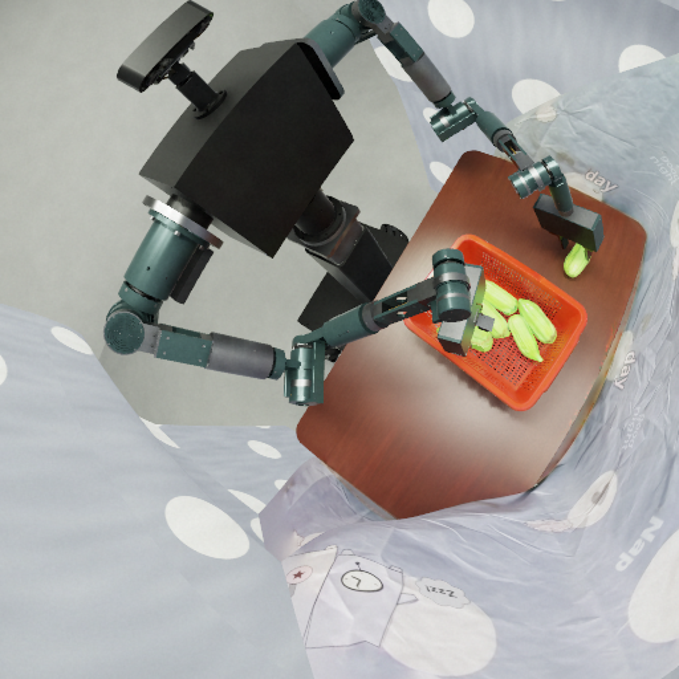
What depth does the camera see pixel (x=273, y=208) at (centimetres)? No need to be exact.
~58 centimeters
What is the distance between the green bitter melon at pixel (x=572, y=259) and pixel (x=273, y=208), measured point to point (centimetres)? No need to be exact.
~68 centimeters
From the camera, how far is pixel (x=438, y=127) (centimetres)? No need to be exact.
~70 centimeters
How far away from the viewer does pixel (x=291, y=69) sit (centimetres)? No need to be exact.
~43 centimeters
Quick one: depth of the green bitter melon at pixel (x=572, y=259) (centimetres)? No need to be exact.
~66 centimeters
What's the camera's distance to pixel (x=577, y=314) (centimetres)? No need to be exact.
~59 centimeters
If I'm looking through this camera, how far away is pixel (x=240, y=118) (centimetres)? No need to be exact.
~42 centimeters
